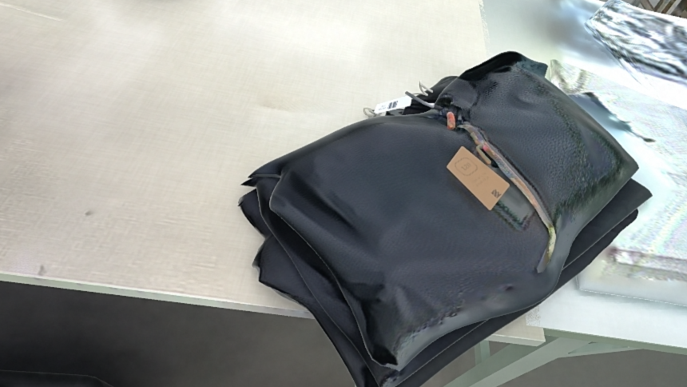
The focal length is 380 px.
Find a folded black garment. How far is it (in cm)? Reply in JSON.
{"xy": [446, 196], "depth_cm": 53.9}
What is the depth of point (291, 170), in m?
0.52
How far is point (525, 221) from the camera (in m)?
0.56
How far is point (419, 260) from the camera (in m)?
0.47
